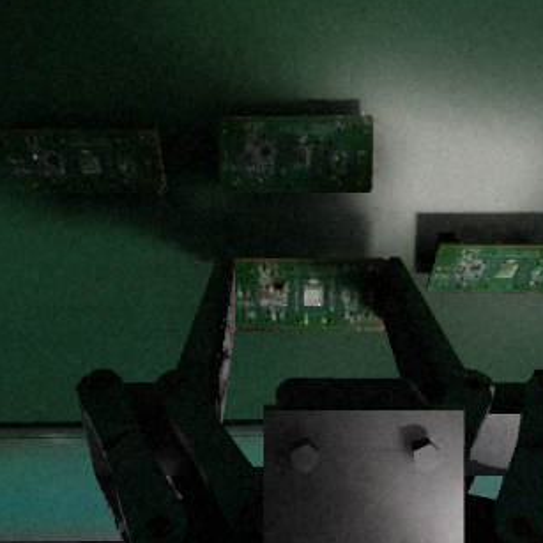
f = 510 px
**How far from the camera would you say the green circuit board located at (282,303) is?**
19.4 cm from the camera.

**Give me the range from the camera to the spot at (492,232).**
Approximately 21.3 cm.

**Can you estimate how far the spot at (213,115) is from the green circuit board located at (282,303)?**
Looks like 7.6 cm.

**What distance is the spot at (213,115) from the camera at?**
About 18.9 cm.

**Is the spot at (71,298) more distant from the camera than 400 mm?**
no

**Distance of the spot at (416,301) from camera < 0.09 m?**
no

